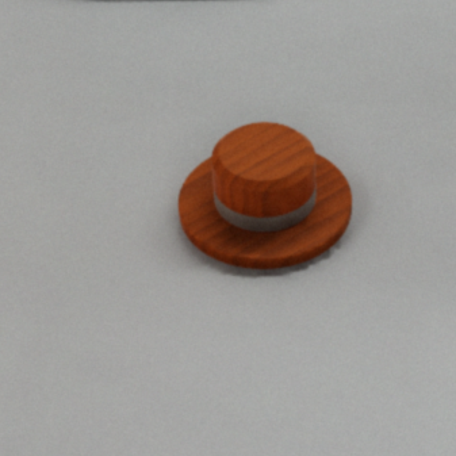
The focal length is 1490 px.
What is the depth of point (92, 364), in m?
0.281
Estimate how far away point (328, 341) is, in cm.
28.6
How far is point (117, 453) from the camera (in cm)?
26.6
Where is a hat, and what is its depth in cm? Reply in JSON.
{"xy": [284, 190], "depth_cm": 29.6}
